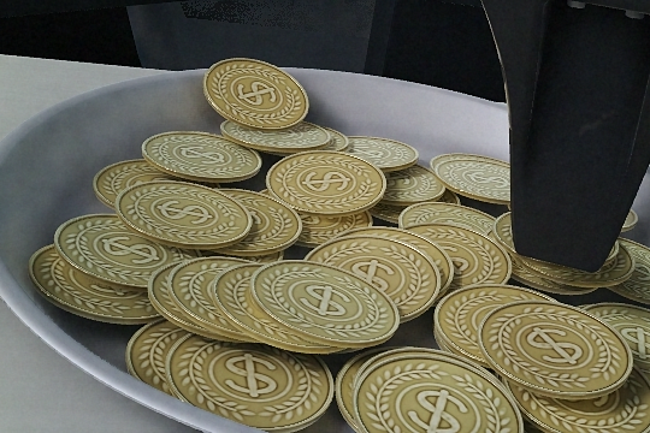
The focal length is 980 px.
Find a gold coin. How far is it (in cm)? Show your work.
Location: (563, 362)
Edges: (479, 324), (629, 374)
Apparent size = sqrt((629 - 479)^2 + (374 - 324)^2) = 158 px
True size: about 3.4 cm
Depth = focal length * true size / apparent size = 980 * 3.4 / 158 = 21.1 cm
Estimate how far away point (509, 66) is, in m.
0.210
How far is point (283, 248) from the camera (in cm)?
24.7
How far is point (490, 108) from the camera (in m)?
0.333
